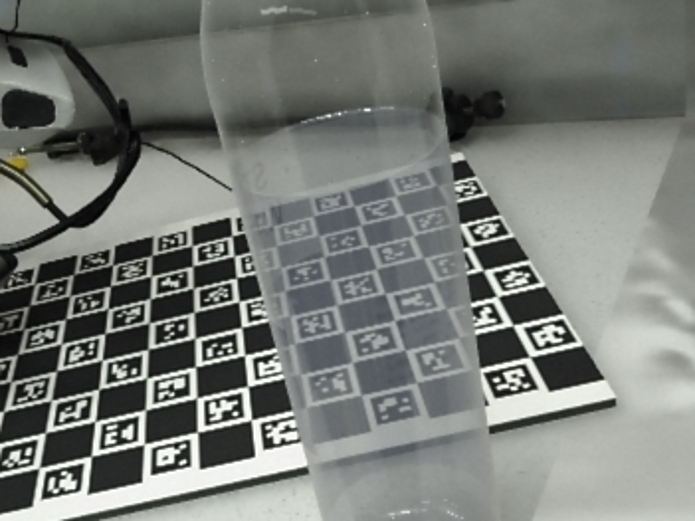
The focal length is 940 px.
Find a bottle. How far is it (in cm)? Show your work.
Pixel: (341, 238)
Endpoints: (254, 267), (459, 216)
Size in pixels = sqrt((459 - 254)**2 + (267 - 216)**2) = 211 px
True size ~ 6.9 cm
Distance from the camera = focal length * true size / size in pixels = 940 * 6.9 / 211 = 30.7 cm
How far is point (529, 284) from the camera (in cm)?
54.4
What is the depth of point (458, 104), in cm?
76.4
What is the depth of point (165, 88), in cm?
95.1
